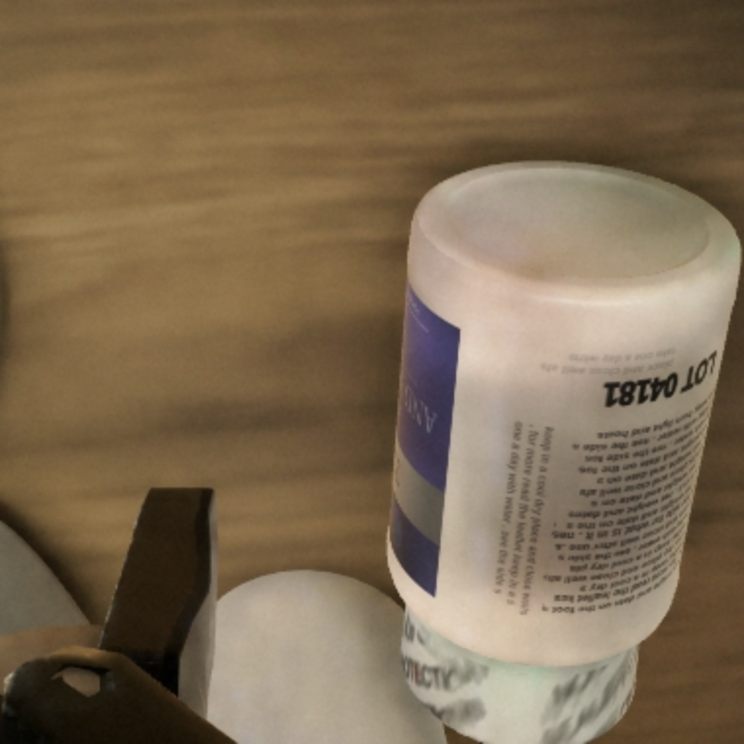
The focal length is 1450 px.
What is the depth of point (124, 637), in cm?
12.1
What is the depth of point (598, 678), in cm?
22.5
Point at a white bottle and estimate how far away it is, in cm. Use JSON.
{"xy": [564, 316], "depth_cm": 18.6}
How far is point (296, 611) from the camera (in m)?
0.25
